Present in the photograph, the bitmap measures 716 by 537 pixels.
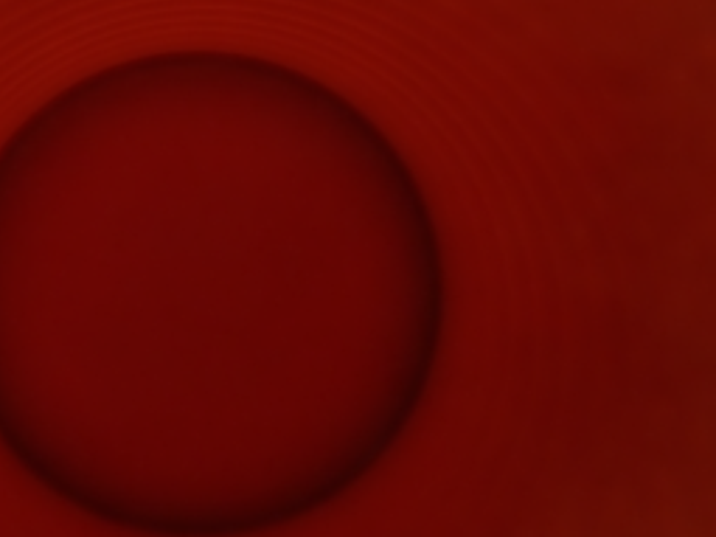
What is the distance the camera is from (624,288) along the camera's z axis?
111 millimetres

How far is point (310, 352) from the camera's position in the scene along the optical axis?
0.152 metres

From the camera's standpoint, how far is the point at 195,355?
0.151 m

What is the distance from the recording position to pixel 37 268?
0.482ft

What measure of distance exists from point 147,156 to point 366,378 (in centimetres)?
3.3

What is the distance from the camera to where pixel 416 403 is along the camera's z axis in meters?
0.153

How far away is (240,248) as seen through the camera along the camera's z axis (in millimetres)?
150

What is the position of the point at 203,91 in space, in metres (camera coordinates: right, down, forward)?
(-0.016, -0.018, 0.147)

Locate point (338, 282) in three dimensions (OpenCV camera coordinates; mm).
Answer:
(-2, 1, 152)

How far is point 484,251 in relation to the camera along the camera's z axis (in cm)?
13.8

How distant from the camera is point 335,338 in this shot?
153 millimetres

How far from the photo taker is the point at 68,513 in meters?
0.147

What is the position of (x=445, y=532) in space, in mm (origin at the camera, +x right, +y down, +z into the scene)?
(8, 24, 133)
